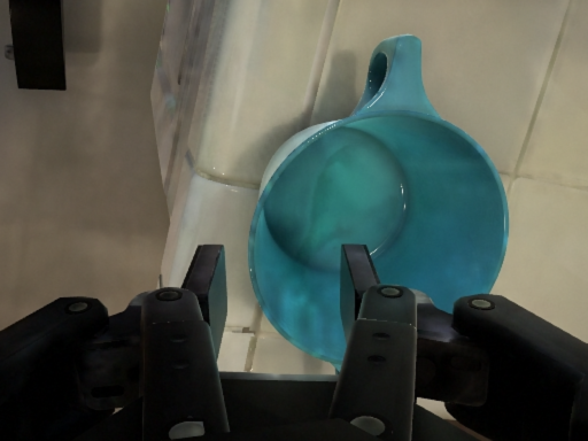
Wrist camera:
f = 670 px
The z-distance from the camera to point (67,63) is 112.6 centimeters.
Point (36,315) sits 13.7 centimeters from the camera.
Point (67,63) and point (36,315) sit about 107.8 centimeters from each other.
